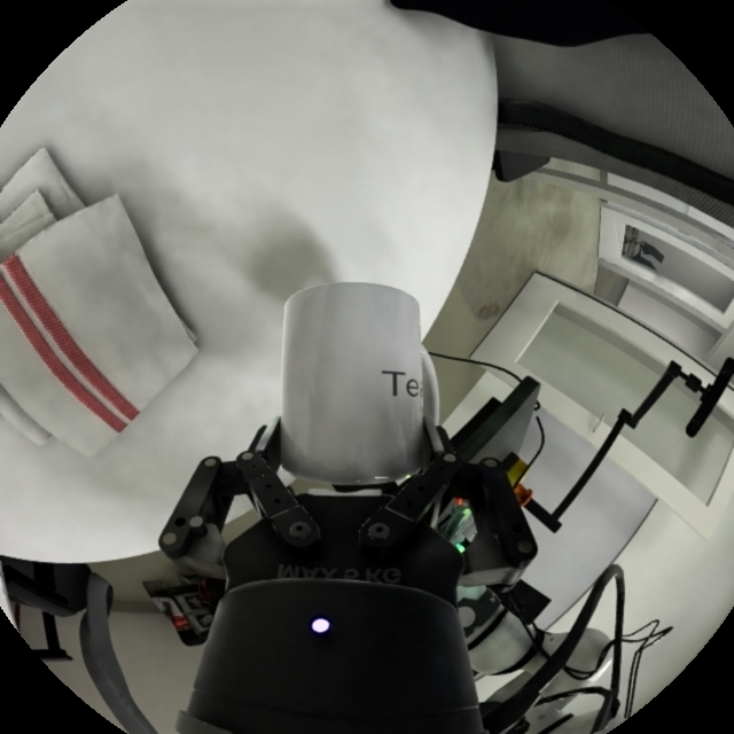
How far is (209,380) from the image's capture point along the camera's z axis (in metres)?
0.23

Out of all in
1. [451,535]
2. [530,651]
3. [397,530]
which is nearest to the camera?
[397,530]

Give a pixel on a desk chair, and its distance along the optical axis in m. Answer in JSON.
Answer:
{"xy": [99, 580], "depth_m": 0.452}

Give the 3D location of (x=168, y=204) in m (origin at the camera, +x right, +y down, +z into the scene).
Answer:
(-0.128, -0.104, 0.145)

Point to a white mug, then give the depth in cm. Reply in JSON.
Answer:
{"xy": [353, 408], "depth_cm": 13.3}

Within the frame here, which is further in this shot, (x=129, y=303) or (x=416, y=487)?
(x=129, y=303)

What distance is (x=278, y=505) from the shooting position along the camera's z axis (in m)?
0.10

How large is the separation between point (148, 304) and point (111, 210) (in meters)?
0.07

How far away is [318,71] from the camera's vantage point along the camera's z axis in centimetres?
14.2

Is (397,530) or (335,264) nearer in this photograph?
(397,530)

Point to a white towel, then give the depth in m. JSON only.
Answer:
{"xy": [72, 372], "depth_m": 0.119}

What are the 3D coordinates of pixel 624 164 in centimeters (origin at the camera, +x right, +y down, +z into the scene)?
(26.3, -20.7, 17.7)

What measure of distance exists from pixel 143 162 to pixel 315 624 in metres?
0.23

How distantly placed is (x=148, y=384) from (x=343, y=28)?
30.7 cm

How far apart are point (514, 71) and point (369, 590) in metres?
0.47

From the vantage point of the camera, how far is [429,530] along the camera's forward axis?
95mm

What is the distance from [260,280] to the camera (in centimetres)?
21.5

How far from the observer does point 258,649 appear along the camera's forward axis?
0.125 ft

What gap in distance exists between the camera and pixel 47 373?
0.346 feet

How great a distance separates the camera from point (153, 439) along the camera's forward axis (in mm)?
219
